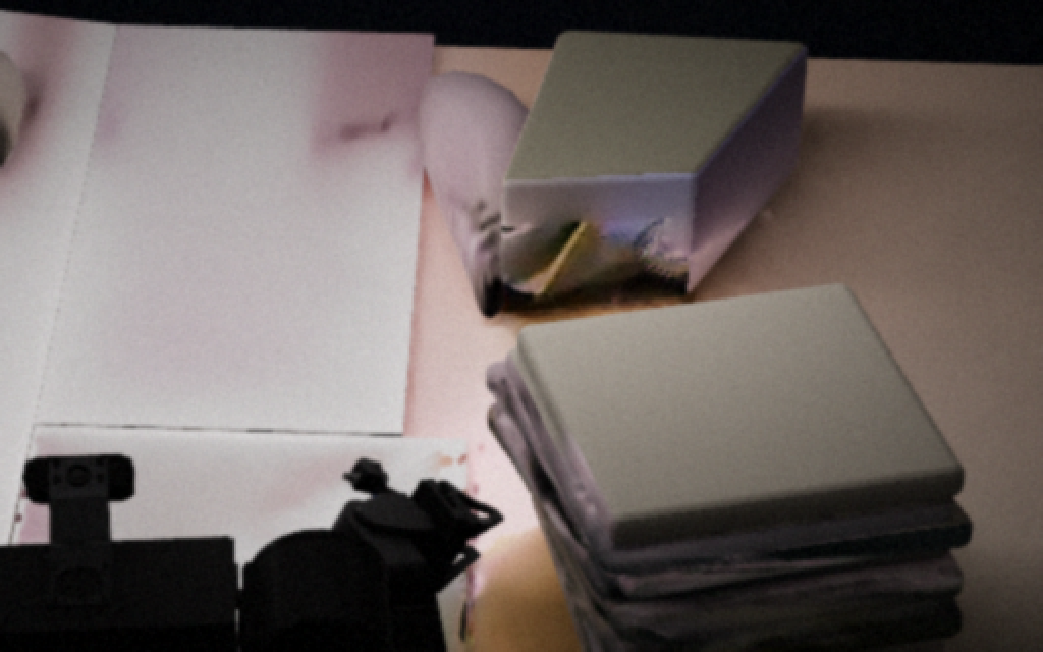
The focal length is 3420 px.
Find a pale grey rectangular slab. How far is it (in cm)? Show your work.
Pixel: (777, 422)
Opposite edges: (560, 437), (912, 386)
Apparent size = sqrt((912 - 560)**2 + (437 - 386)**2) = 356 px
Actual size ~ 37.0 cm
Depth = focal length * actual size / apparent size = 3420 * 37.0 / 356 = 355.4 cm
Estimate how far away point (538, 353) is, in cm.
352.8
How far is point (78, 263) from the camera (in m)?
4.19
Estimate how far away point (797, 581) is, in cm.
344.4
